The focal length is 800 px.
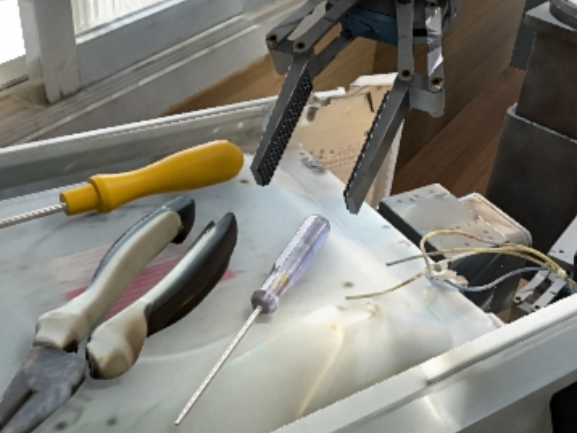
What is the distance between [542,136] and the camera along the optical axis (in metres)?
1.050

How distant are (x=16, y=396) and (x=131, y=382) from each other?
2.09 inches

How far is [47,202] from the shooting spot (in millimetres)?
524

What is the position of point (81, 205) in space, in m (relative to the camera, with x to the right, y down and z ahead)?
(-0.124, -0.006, 0.501)

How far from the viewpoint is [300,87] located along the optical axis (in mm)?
481

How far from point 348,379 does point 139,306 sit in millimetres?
117

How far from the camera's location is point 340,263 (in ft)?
1.618

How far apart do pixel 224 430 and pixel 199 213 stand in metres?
0.173

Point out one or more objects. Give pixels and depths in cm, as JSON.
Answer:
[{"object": "yellow handled screwdriver", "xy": [78, 200], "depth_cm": 49.9}, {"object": "pliers", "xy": [10, 419], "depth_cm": 37.4}, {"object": "clear handled screwdriver", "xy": [292, 256], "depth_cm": 46.7}]

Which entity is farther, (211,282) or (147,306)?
(211,282)

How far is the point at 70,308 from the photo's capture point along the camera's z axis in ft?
1.366

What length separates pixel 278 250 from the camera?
0.500 m

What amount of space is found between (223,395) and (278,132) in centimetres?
15.6

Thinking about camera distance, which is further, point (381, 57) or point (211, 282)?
point (381, 57)

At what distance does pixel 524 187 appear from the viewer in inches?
43.32

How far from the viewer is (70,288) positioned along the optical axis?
458mm

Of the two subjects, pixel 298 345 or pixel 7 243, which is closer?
pixel 298 345

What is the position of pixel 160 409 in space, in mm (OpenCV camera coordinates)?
(-61, 94, 390)
